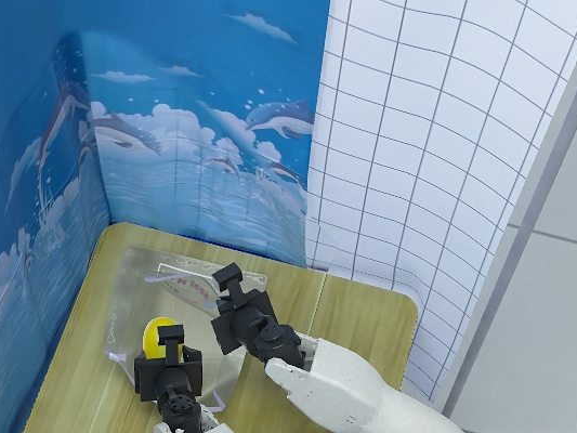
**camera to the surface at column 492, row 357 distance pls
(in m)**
2.96 m.

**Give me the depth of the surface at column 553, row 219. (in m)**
3.18 m.

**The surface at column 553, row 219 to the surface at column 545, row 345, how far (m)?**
0.37 m.

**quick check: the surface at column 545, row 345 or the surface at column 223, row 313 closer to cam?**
The surface at column 223, row 313.

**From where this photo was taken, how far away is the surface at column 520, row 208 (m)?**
3.19 m.

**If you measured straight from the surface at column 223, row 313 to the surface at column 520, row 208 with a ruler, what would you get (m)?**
1.49 m.

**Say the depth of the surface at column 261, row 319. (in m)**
1.82 m.

